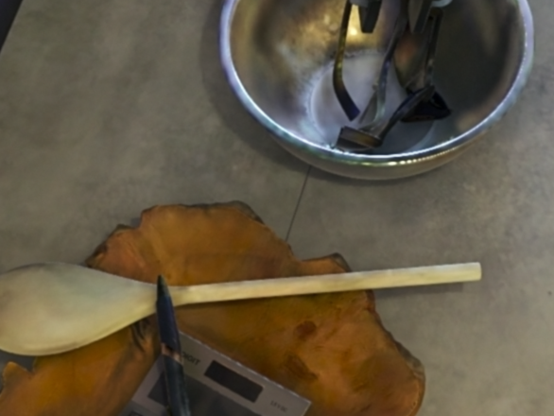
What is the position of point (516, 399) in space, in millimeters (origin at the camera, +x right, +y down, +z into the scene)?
(144, 115, 1411)

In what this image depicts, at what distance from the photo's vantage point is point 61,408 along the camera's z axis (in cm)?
138.0

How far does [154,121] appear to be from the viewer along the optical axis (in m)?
1.531

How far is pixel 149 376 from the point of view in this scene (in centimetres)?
138.8

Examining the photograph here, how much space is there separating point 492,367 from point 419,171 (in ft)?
0.425

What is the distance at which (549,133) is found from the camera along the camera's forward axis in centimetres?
152.0

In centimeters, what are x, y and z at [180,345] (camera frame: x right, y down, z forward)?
(-5.6, 8.0, 136.7)

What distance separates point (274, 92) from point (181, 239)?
142 millimetres

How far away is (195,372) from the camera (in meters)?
1.382

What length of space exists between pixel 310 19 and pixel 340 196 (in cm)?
12.9

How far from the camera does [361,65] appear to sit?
155.1 centimetres

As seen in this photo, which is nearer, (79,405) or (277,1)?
(79,405)

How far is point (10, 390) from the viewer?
4.495ft

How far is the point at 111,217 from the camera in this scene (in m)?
1.489

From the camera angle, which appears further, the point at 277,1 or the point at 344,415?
the point at 277,1

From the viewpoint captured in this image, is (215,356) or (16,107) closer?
(215,356)

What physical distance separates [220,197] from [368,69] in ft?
0.452
